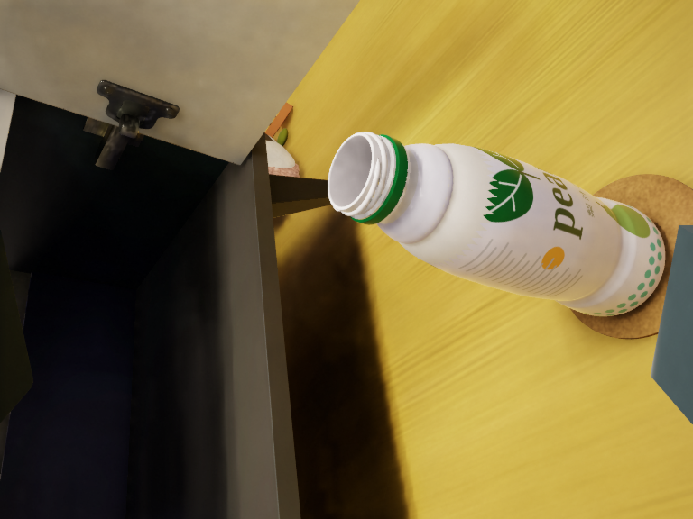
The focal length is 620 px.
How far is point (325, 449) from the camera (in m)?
0.597
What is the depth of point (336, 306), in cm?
63.3
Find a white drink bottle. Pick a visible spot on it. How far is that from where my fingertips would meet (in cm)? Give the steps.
Where the fingertips would meet: pixel (339, 304), depth ≈ 7.6 cm
White drink bottle: pixel (449, 206), depth ≈ 27.3 cm
Ahead = object depth - fingertip depth = 27.3 - 7.6 = 19.7 cm
Right of the fingertips ≈ 4.6 cm
Down from the fingertips ≈ -2.9 cm
Distance = sqrt(ahead^2 + right^2 + down^2) = sqrt(19.7^2 + 4.6^2 + (-2.9)^2) = 20.4 cm
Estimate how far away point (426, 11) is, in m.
0.610
